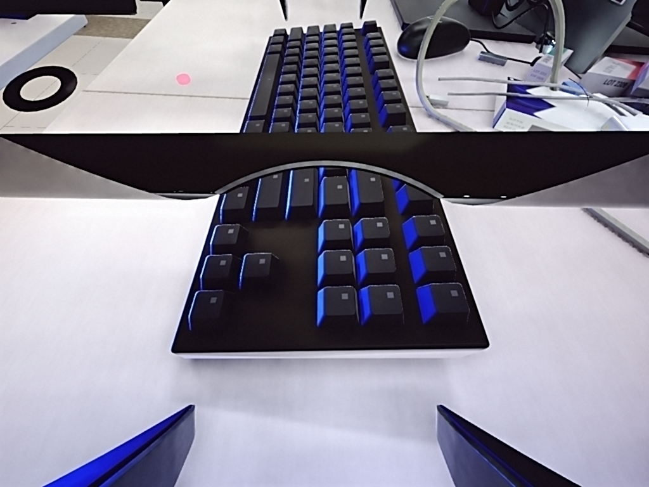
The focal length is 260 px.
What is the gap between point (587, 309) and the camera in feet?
0.52

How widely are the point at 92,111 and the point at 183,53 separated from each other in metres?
0.14

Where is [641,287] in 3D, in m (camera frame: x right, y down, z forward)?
(0.205, 0.028, 0.170)

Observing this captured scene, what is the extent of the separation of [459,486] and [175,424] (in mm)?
89

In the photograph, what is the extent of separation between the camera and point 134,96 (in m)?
0.26

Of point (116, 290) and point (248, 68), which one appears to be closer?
point (116, 290)

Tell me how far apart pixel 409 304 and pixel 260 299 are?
6.7cm

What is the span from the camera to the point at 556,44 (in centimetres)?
24.4

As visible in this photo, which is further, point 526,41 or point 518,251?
point 526,41

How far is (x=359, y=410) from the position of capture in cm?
12.1

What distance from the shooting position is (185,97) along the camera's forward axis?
0.26 m

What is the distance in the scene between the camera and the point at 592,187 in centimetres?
1.3

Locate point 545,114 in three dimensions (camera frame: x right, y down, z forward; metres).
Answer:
(0.208, -0.122, 0.248)

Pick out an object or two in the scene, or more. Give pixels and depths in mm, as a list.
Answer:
- grey cable (423, 47): 249 mm

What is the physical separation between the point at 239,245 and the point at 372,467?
0.12m

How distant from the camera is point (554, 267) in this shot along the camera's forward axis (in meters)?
0.17

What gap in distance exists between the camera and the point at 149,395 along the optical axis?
0.390 ft

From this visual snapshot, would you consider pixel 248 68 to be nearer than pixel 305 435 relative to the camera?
No
